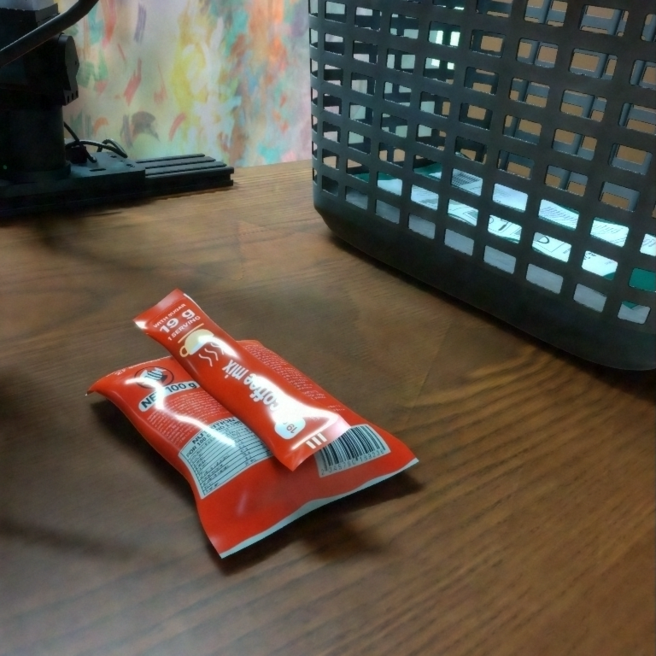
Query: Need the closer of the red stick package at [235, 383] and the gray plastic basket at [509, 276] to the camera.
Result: The red stick package
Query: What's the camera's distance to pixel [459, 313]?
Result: 538mm
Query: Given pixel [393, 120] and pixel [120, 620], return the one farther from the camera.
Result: Pixel [393, 120]
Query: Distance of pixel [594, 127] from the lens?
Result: 413mm
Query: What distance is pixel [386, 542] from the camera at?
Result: 316mm
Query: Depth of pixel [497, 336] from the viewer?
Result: 511mm
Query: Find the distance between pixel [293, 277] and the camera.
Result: 563mm
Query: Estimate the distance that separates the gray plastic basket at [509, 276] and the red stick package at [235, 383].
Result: 235mm
